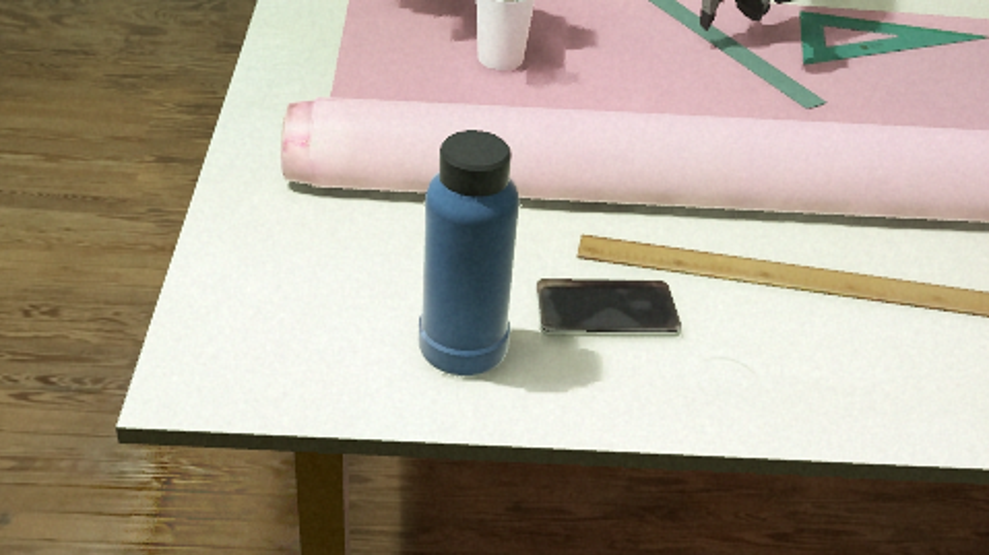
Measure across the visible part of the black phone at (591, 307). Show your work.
Physical span ≈ 15.4 cm
Endpoints: (537, 307), (674, 307)
Span in the image = 674 − 537 = 137 px
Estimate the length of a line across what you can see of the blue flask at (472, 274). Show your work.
Physical span ≈ 8.6 cm
Endpoints: (423, 271), (511, 278)
Span in the image = √((511 − 423)² + (278 − 271)²) = 88 px
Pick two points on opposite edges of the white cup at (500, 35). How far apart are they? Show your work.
Physical span ≈ 7.2 cm
Endpoints: (476, 35), (528, 35)
Span in the image = 528 − 476 = 52 px
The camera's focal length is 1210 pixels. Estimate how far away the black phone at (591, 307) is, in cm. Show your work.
Distance = focal length × physical span / span in the image = 1210 × 15.4 / 137 = 136.0 cm
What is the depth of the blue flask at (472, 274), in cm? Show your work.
Distance = focal length × physical span / span in the image = 1210 × 8.6 / 88 = 118.2 cm
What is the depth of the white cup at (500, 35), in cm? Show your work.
Distance = focal length × physical span / span in the image = 1210 × 7.2 / 52 = 167.5 cm
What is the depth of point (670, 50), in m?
1.801
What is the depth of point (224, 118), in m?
1.564
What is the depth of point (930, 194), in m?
1.480
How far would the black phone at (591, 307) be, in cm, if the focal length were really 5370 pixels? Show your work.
Distance = focal length × physical span / span in the image = 5370 × 15.4 / 137 = 603.6 cm
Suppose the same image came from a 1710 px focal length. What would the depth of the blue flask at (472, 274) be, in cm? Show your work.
Distance = focal length × physical span / span in the image = 1710 × 8.6 / 88 = 167.1 cm
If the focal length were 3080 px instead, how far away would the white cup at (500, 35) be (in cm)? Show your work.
Distance = focal length × physical span / span in the image = 3080 × 7.2 / 52 = 426.5 cm
